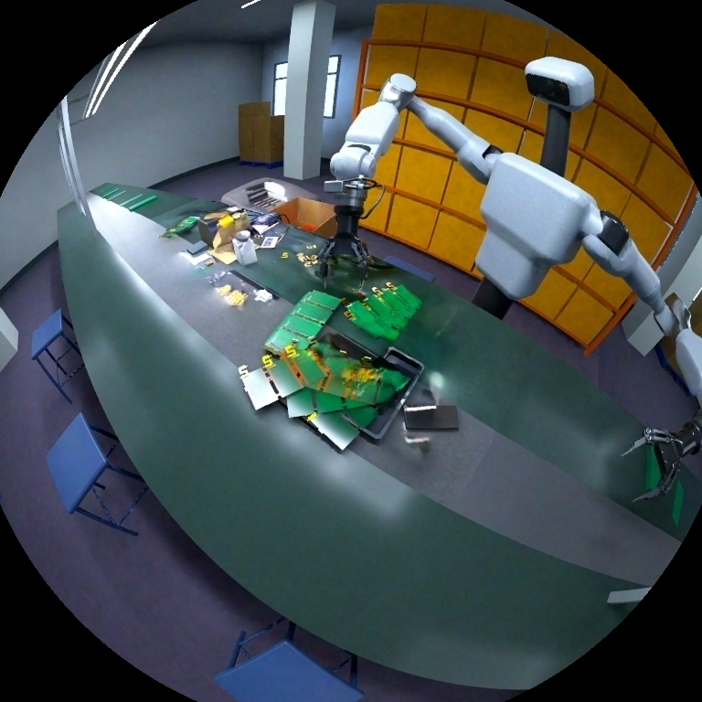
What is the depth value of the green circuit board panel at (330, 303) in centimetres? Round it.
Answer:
63 cm
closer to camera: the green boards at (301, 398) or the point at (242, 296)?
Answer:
the green boards at (301, 398)
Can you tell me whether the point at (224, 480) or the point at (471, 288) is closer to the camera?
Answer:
the point at (224, 480)
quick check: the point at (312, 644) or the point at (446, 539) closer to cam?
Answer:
the point at (446, 539)
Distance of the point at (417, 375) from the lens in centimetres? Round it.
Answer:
52 cm
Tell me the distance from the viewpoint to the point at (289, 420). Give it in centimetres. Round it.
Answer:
45 cm
